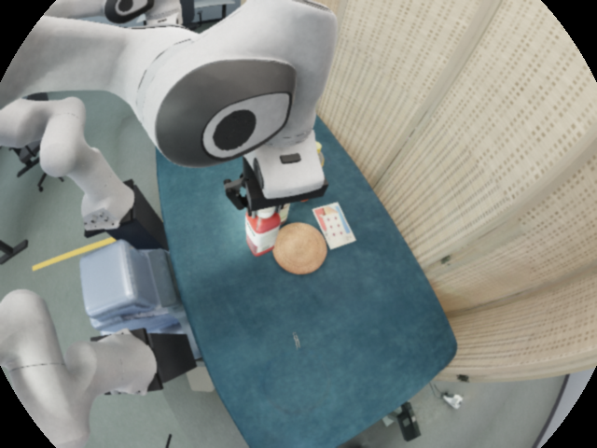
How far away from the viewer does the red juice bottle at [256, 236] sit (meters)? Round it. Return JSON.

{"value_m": 0.45}

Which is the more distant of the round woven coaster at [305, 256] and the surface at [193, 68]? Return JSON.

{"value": "round woven coaster at [305, 256]"}

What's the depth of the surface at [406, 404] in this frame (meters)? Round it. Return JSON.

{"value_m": 0.86}

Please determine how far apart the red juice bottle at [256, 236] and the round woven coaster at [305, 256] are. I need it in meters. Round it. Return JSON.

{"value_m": 0.22}

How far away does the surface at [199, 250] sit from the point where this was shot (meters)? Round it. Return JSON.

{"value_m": 0.59}

